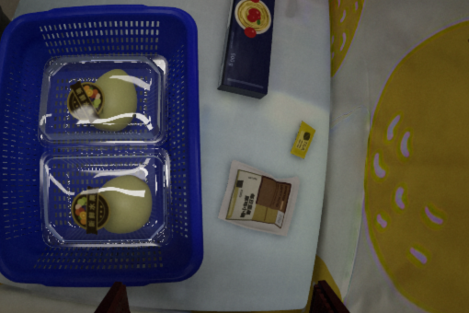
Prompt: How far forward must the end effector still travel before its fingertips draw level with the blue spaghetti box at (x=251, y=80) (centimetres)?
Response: About 34.0 centimetres along the axis.

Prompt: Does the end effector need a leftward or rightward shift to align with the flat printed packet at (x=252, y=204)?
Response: Easy: right.

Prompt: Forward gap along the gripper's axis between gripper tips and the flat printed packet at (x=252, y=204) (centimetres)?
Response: 31.1 centimetres ahead.

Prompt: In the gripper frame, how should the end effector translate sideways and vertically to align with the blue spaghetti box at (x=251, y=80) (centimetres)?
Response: Move the gripper 5.7 centimetres right and 14.8 centimetres up.

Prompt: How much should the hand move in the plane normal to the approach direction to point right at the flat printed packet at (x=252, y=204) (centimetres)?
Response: In the tool frame, pointing the fingers straight at the flat printed packet at (x=252, y=204) calls for a shift of 5.7 centimetres right and 4.3 centimetres down.

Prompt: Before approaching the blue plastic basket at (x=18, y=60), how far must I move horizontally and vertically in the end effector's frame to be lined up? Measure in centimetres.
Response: To center the blue plastic basket at (x=18, y=60) on the tool axis, the gripper moves 26.9 centimetres left and 18.0 centimetres up.

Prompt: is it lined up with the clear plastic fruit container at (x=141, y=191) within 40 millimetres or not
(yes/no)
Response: no

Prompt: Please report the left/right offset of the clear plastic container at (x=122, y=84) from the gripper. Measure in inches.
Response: About 4.7 inches left, I think.

